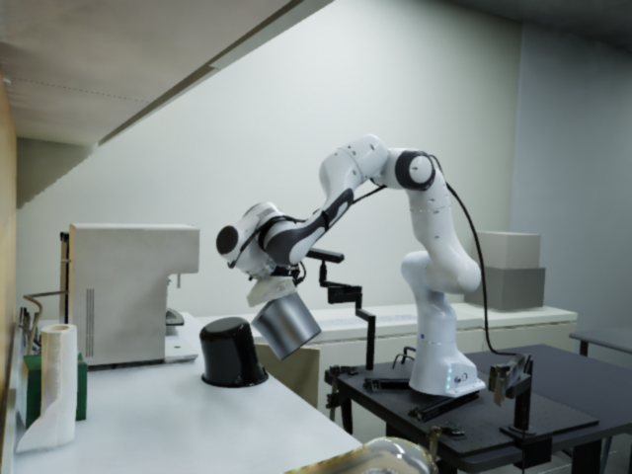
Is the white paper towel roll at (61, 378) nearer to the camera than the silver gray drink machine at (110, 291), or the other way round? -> white paper towel roll
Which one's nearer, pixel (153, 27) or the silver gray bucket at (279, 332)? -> pixel (153, 27)
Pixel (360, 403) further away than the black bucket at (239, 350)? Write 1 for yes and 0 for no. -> 1
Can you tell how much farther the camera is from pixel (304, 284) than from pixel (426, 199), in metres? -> 1.5
